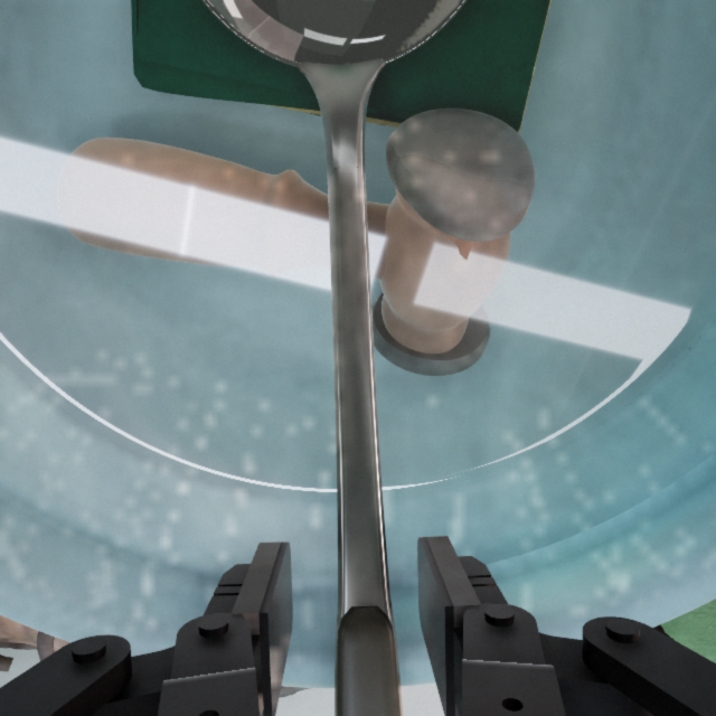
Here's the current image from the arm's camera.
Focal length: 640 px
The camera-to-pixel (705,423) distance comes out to 153 millimetres.
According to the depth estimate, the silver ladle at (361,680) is 147 millimetres from the camera.
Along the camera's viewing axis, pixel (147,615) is 154 millimetres out.
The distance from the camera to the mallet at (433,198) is 139 millimetres.
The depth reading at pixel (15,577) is 143 millimetres.
